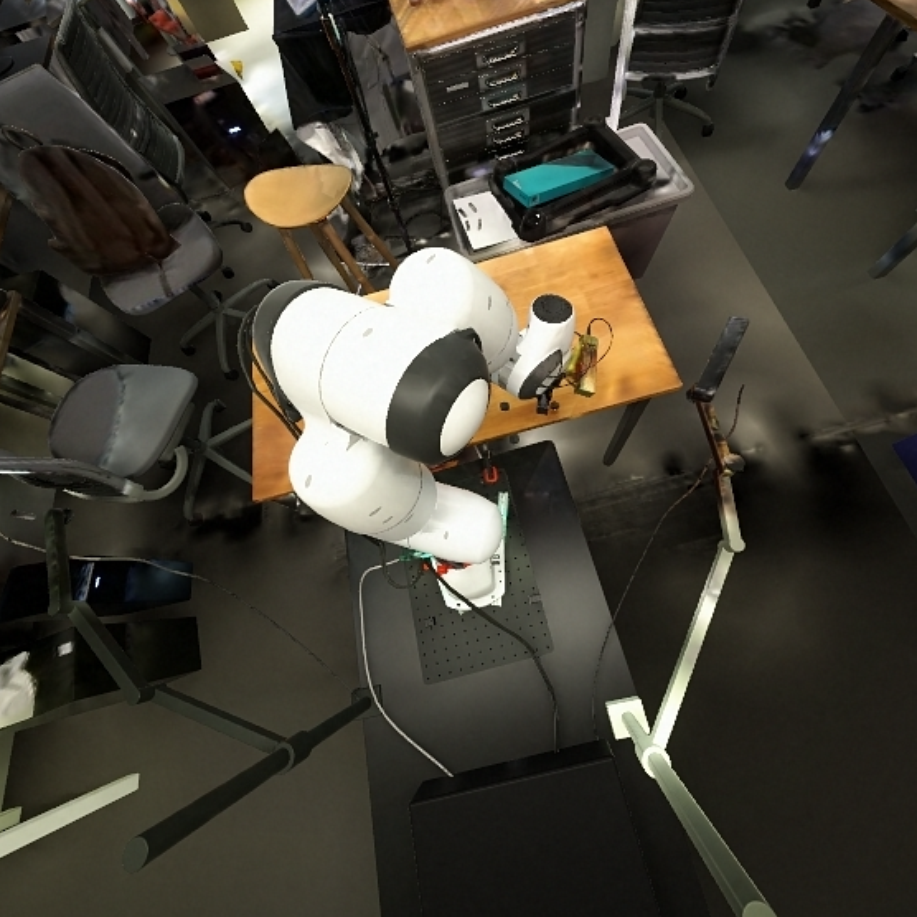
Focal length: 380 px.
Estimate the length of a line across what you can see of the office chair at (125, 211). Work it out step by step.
Real size ≈ 57.0 cm
Endpoints: (74, 266), (161, 174)
Size in pixels = √((161 - 74)² + (266 - 174)²) = 127 px
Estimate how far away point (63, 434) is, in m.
1.464
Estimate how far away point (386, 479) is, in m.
0.355
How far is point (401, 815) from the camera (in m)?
0.797
